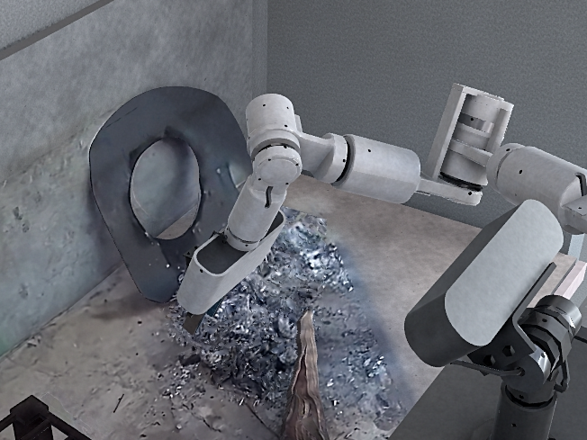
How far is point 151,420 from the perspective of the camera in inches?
65.34

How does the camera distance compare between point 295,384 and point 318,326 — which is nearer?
point 295,384

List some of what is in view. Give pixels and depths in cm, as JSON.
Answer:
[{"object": "dark grey oval ring", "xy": [145, 252], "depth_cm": 186.8}]

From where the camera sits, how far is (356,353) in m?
1.795

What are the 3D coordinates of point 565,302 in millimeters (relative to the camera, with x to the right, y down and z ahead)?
(188, 57, 719)

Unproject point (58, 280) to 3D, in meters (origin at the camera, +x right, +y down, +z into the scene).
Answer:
(-0.408, 0.105, 1.826)

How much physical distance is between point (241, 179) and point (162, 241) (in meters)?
0.261

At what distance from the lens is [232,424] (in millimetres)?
1657

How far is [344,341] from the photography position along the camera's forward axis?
5.967 feet

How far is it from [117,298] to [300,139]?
2.508ft

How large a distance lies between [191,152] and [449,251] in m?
0.546

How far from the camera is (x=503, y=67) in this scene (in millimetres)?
1920

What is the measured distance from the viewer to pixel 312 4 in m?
2.094

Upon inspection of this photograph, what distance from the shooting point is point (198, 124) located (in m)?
2.039

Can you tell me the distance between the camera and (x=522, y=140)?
197.4 cm

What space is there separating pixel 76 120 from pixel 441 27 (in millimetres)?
702

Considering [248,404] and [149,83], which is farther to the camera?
[149,83]

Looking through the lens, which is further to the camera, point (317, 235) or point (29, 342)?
point (317, 235)
